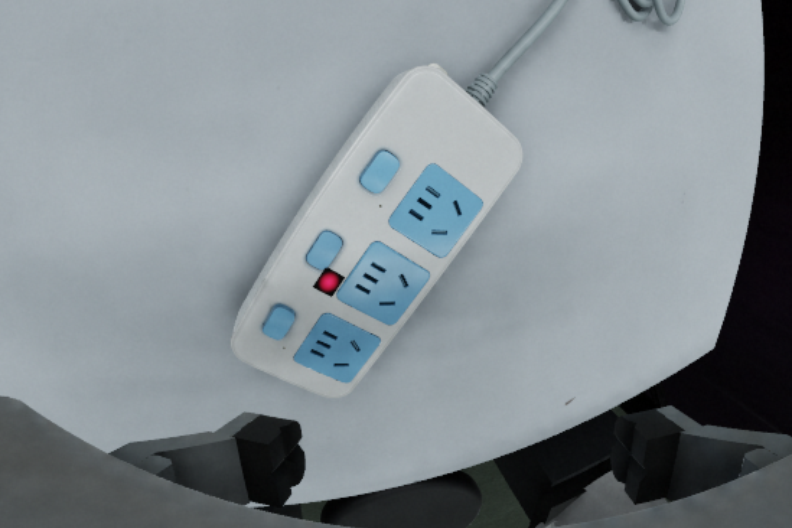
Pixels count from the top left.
- how should the end effector move to reach the white power strip near (432, 178), relative to itself
(in inches) A rough figure will do. Reply in plain English.
- Roughly 0 inches to the left, 3 inches up and 3 inches forward.
- How far must I translate sideways so my jaws align with the surface at (287, 132) in inches? A rough figure will do. Reply in plain English.
- 3 inches to the left, roughly.
- In gripper coordinates, how is the surface at (225, 287) offset from the fingertips in inches? A rough figure will do. Reply in plain English.
- Estimate: 5 inches to the left, 1 inch up and 4 inches forward.
- In the tool frame, what's the up-or-down component of the offset to the surface at (287, 132) from the tool axis in inches? A rough figure will do. Reply in plain English.
- Just 4 inches up.
- Report the distance the surface at (287, 132) lies ahead of the fingertips along the gripper's heading. (in inches) A rough figure will do. Reply in plain English.
- Roughly 3 inches ahead of the tips.
